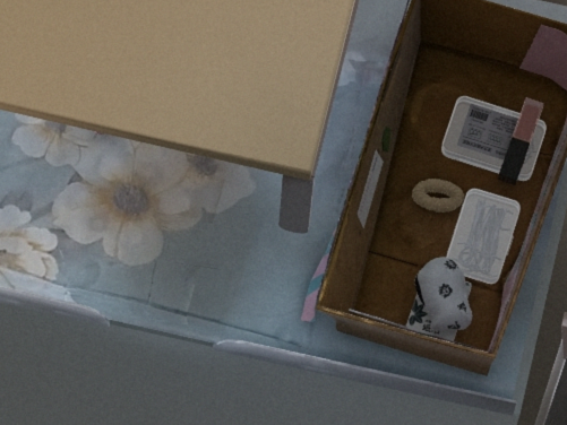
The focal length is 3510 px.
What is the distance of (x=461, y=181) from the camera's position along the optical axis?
3297 mm

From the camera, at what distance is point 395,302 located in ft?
10.706

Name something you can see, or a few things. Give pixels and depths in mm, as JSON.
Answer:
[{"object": "beige hair tie", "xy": [458, 193], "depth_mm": 3279}, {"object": "translucent plastic case", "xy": [492, 216], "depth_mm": 3266}]

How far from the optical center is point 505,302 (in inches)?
126.47

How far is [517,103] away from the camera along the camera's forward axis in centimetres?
331.9

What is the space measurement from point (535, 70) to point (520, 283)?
0.814ft

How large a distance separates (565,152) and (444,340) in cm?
21.1

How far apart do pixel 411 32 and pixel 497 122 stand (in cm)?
11.9

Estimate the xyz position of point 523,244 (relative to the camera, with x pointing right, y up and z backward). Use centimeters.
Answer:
(22.2, -3.0, -324.7)

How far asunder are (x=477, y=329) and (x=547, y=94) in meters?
0.240

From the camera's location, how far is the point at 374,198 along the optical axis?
10.694 feet

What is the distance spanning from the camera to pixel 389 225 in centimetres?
328.4

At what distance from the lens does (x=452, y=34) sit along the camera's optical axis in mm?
3308

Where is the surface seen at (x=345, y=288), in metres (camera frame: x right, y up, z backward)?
(0.057, -0.070, -3.221)

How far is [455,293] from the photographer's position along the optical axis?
3.217 m
